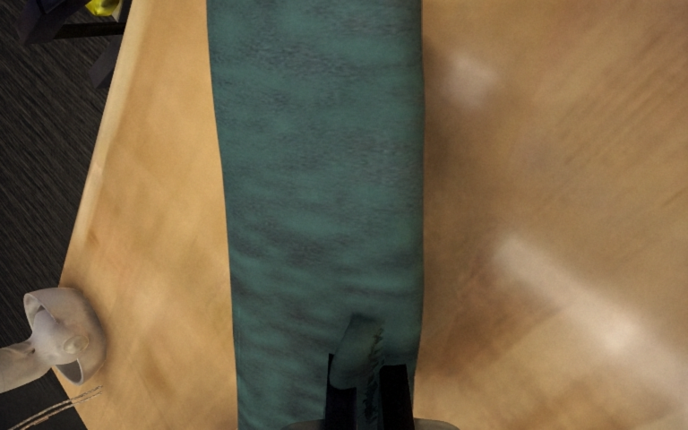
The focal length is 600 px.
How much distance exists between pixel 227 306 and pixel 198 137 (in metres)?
0.12

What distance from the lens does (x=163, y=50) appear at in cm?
37.6

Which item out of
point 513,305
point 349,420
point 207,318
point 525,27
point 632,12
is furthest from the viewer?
point 207,318

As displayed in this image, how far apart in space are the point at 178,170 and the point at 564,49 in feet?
0.89

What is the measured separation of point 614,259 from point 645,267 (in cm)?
1.1

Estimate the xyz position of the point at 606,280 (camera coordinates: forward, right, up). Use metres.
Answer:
(0.228, 0.100, -0.025)

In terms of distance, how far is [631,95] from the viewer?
0.20 meters

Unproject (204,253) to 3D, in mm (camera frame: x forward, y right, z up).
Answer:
(411, -96, -27)

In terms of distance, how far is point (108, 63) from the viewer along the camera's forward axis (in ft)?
1.85

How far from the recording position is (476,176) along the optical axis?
9.96 inches

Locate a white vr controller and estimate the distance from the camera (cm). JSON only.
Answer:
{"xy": [69, 323], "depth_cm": 53.8}

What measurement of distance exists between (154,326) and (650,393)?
0.38 meters

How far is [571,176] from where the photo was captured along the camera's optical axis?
226 millimetres

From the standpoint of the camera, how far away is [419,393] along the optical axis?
31.2 cm

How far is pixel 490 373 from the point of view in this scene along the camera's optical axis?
27.7 centimetres

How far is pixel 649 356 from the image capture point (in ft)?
0.74

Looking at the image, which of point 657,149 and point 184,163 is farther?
point 184,163
